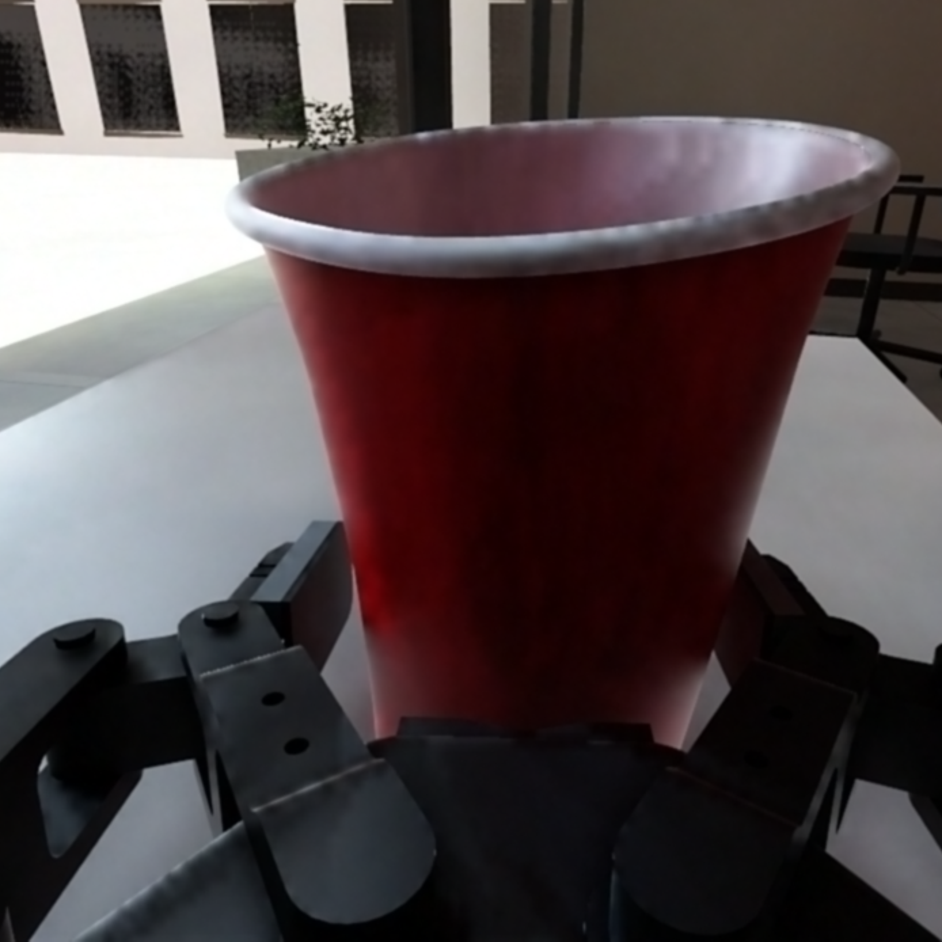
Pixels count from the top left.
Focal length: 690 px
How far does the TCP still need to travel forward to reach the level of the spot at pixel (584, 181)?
1.4cm

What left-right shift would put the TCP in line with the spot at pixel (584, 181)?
1.2cm right

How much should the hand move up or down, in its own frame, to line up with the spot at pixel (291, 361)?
0.4cm up

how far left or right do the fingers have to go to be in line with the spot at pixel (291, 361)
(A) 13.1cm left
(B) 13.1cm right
(A)

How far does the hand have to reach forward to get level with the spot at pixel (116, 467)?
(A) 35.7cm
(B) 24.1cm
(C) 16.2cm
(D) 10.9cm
(D)

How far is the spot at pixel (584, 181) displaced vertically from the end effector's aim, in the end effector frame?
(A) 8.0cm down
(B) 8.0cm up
(B)

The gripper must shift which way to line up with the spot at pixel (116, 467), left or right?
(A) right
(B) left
(B)

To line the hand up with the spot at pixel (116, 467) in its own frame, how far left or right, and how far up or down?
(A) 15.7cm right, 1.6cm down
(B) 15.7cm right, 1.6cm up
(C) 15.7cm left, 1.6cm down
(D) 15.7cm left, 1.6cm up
(C)

